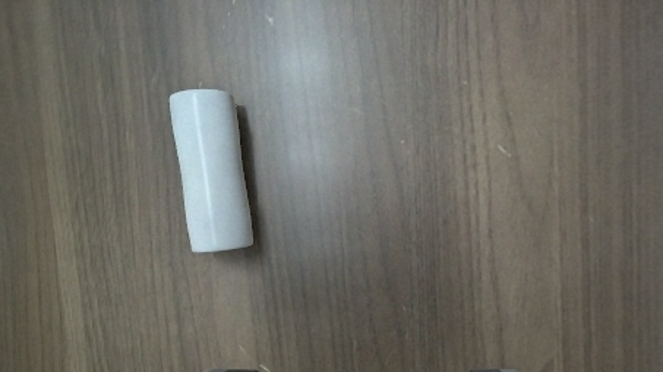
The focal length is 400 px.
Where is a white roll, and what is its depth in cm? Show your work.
Location: (215, 141)
Edges: (200, 89), (223, 250)
Size in pixels = √((223 - 200)² + (250 - 89)²) = 163 px
Actual size ≈ 7.8 cm
Distance from the camera = focal length × actual size / size in pixels = 400 × 7.8 / 163 = 19.1 cm
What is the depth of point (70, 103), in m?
0.221
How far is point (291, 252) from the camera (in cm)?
22.5
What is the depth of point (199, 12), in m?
0.214
